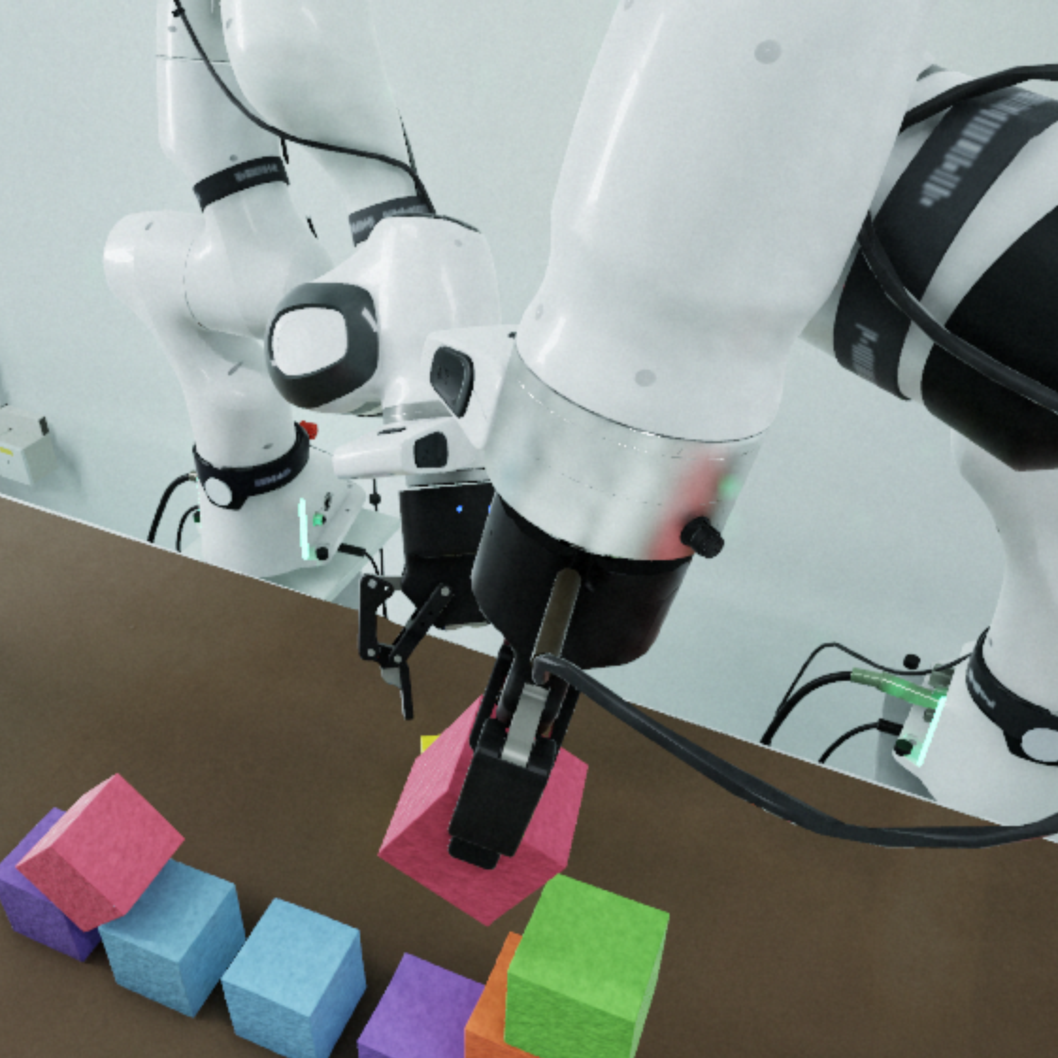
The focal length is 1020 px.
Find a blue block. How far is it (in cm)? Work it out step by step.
Pixel: (312, 972)
Endpoints: (262, 1046), (327, 916)
Size in the image = √((327 - 262)² + (1046 - 916)²) = 145 px
Real size ≈ 8.8 cm
Depth = focal length · real size / size in the image = 1020 · 8.8 / 145 = 61.9 cm
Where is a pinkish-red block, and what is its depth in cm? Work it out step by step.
Pixel: (114, 845)
Endpoints: (56, 905), (150, 805)
Size in the image = √((150 - 56)² + (905 - 805)²) = 137 px
Real size ≈ 8.4 cm
Depth = focal length · real size / size in the image = 1020 · 8.4 / 137 = 62.5 cm
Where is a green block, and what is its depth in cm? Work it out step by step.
Pixel: (579, 964)
Endpoints: (515, 955), (650, 1003)
Size in the image = √((650 - 515)² + (1003 - 955)²) = 143 px
Real size ≈ 7.1 cm
Depth = focal length · real size / size in the image = 1020 · 7.1 / 143 = 50.6 cm
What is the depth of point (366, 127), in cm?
76.4
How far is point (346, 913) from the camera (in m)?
0.713
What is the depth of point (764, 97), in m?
0.246
